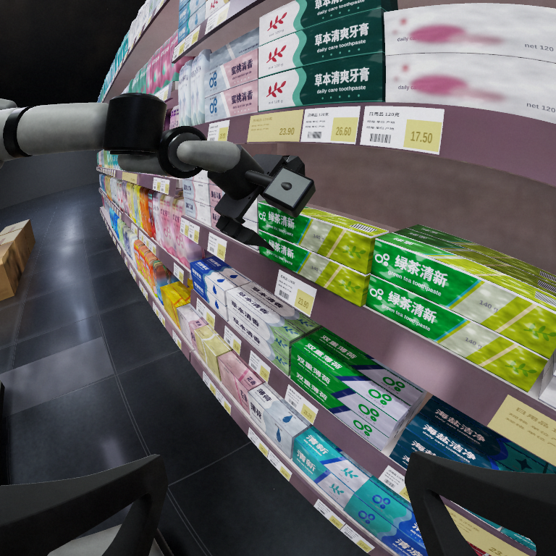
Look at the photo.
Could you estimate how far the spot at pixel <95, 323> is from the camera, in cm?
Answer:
138.7 cm.
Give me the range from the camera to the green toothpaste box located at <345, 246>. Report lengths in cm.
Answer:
33.7 cm.
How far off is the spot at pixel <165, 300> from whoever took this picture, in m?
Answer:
1.121 m.
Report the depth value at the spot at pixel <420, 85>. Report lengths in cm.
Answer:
20.3 cm.
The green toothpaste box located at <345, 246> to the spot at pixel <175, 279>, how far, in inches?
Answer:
40.1 in.
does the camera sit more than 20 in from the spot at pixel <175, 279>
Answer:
Yes.
